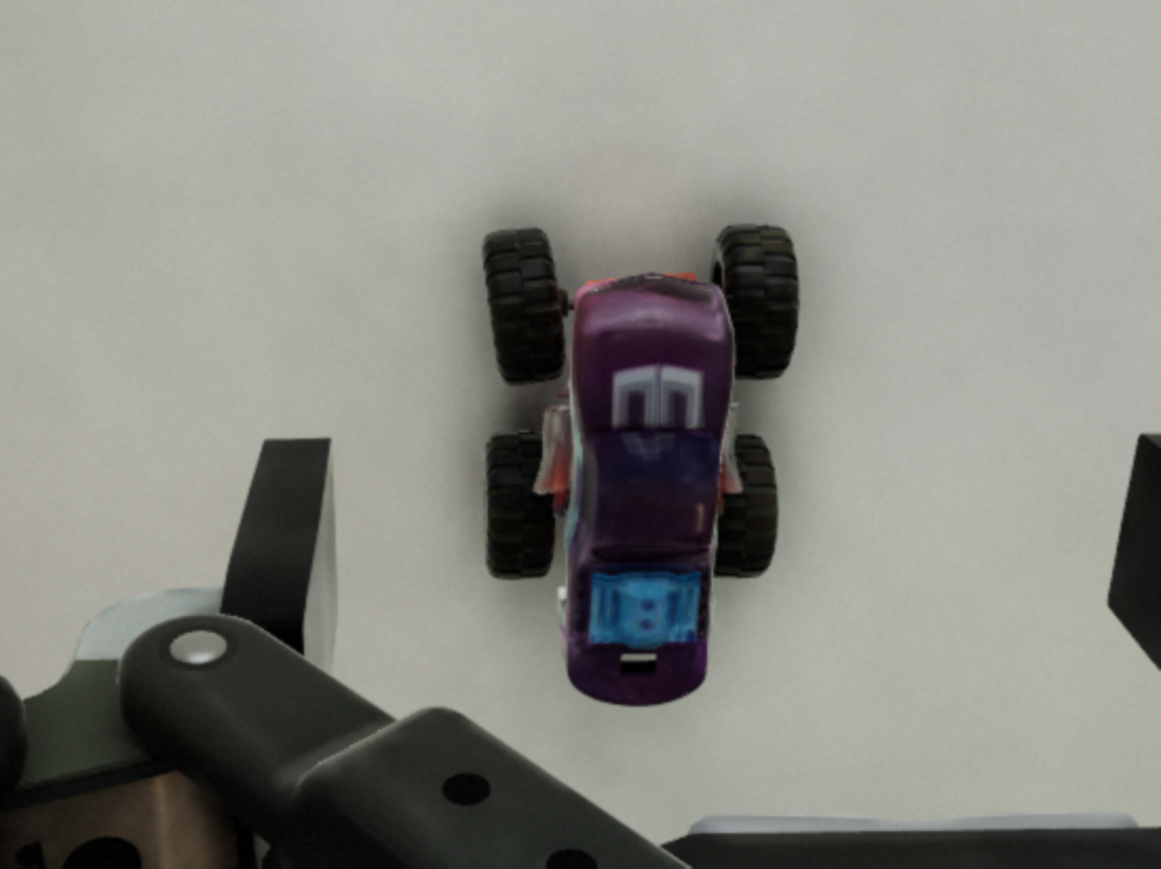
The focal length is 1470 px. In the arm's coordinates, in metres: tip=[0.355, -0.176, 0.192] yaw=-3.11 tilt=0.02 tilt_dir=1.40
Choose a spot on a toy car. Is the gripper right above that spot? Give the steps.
Toy car: at (646, 378)
Spot straight below the gripper: (608, 198)
Offset right in the image ≈ 0.001 m
Offset up in the image ≈ -0.016 m
Image right, in the arm's axes = (cos(yaw), sin(yaw)) = (cos(-3.11), sin(-3.11)) = (-1.000, -0.032)
Image up, in the arm's axes = (-sin(yaw), cos(yaw)) = (0.032, -1.000)
Move = offset right × image right + offset up × image up = 0.001 × (-1.000, -0.032) + (-0.016) × (0.032, -1.000) = (-0.002, 0.016) m
Goal = tip + move = (0.355, -0.176) + (-0.002, 0.016) = (0.353, -0.160) m
Distance to move = √((-0.002)² + 0.016²) = 0.016 m
Lined up (within 0.02 m)? 0.016 < 0.02, so yes
